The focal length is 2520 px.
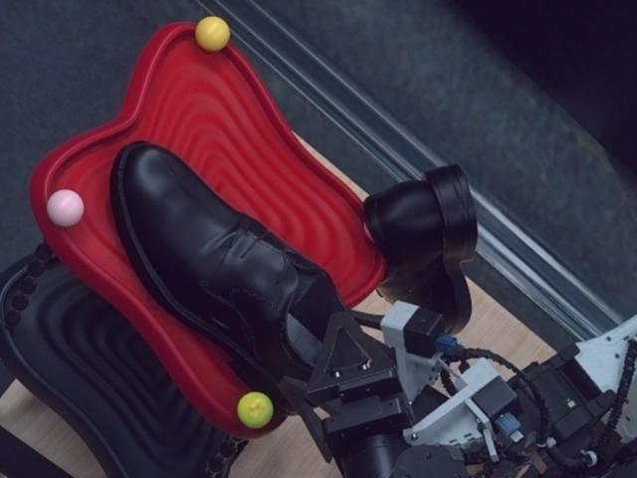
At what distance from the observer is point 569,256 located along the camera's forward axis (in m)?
3.736

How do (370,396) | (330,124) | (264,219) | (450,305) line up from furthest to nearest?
(330,124)
(450,305)
(264,219)
(370,396)

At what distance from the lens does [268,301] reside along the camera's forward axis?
2146mm

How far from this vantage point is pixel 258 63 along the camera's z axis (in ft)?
12.206

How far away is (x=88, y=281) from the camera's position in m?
2.156

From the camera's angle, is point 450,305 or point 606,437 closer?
point 606,437

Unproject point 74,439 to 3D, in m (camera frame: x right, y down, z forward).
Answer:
(-0.244, 0.200, 2.511)

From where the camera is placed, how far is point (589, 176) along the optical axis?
3.827m

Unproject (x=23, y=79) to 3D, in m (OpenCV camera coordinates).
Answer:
(-0.418, -0.226, 3.563)

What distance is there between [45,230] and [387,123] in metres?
1.604

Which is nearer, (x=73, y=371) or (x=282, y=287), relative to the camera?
(x=282, y=287)

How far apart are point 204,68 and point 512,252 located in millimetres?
1442

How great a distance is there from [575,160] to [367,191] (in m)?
0.363

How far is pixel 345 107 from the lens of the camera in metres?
3.689

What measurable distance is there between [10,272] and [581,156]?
1.676 metres

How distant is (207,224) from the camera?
2157 millimetres

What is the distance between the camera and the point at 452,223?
7.607ft
